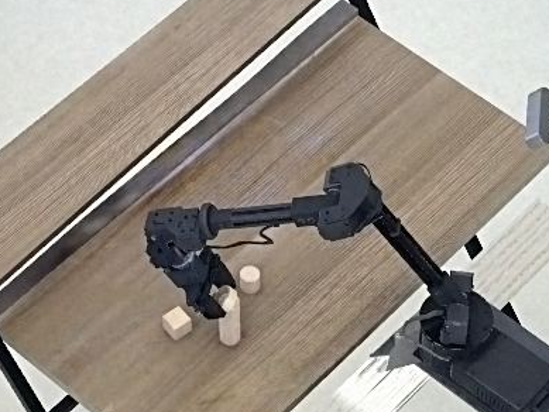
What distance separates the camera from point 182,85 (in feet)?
10.003

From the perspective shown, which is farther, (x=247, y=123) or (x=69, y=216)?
(x=247, y=123)

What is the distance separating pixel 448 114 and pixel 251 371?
55.3 centimetres

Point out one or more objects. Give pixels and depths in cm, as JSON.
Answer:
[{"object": "light wooden cube", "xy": [181, 325], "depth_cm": 292.3}, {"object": "tall light wooden cylinder", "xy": [233, 328], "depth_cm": 290.2}]

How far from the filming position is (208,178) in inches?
122.64

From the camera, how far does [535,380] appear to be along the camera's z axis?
283.2cm

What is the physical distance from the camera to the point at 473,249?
11.529 feet

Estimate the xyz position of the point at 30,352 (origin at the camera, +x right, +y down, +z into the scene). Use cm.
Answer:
(-34.5, 20.7, 292.9)

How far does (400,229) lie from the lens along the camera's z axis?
2715 mm

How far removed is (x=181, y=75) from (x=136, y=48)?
0.283 ft

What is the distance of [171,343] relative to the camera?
9.641ft

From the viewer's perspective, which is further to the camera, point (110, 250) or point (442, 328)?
point (110, 250)

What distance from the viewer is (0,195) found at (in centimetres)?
292.7

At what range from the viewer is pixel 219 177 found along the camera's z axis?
3117 mm

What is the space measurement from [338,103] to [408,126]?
0.381ft

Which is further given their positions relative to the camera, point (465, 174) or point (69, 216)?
point (465, 174)

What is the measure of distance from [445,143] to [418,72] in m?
0.145

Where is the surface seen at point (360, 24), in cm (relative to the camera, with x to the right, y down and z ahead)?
(13.7, -28.8, 330.0)
